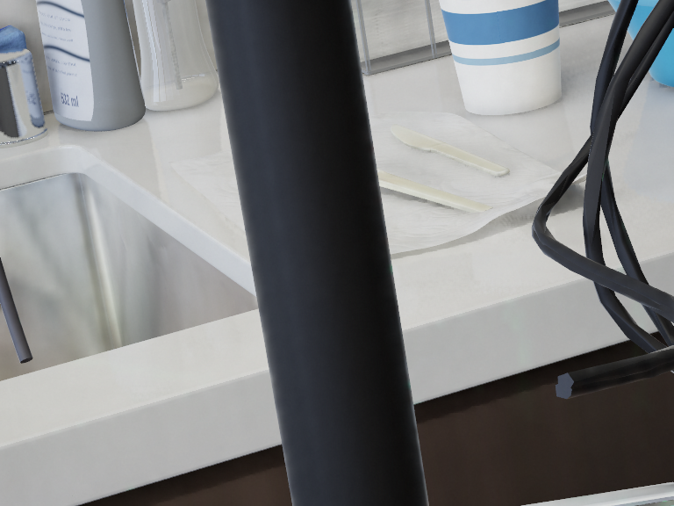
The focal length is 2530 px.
Report the depth value at point 341,178.
=> Approx. 0.56 metres.
Report the depth value at the soap bottle at pixel 103,94.
=> Approx. 1.67 metres.
Report the depth value at point 17,154.
=> Approx. 1.66 metres.
Report the depth value at the beige spoon at pixel 457,202.
=> Approx. 1.39 metres.
Report the depth value at point 464,300.
=> Approx. 1.26 metres.
Report the depth value at point 170,480.
=> Approx. 1.21 metres.
